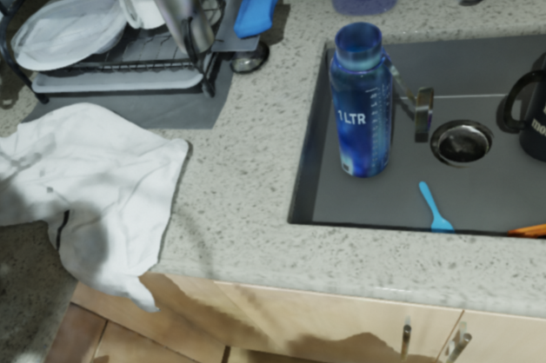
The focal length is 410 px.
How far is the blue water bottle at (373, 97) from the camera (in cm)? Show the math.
Real size ≈ 15.0 cm
Opposite edges: (333, 103), (433, 90)
Size in pixels = √((433 − 333)² + (103 − 90)²) = 101 px
Distance = focal length × real size ÷ size in pixels = 410 × 15.0 ÷ 101 = 60.9 cm
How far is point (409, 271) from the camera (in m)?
0.522
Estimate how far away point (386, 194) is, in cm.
76.0
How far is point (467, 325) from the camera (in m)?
0.648
